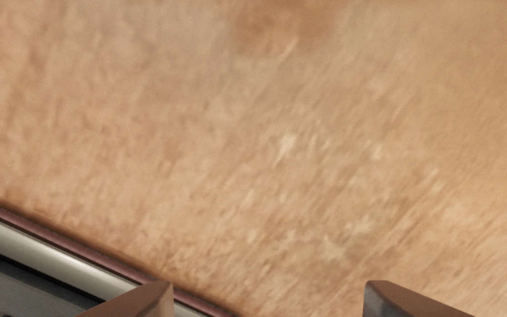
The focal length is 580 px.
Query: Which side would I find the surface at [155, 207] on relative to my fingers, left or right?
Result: left
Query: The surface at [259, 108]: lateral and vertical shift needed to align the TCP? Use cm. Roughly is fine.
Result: left 0, then up 1
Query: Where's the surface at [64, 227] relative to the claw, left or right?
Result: left
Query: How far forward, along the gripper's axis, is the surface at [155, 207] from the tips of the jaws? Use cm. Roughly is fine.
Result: 10
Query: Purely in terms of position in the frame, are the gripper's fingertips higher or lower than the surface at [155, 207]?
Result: lower
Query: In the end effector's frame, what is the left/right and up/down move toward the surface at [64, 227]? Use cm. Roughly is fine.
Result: left 7, then down 4
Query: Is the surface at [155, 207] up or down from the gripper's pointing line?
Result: down
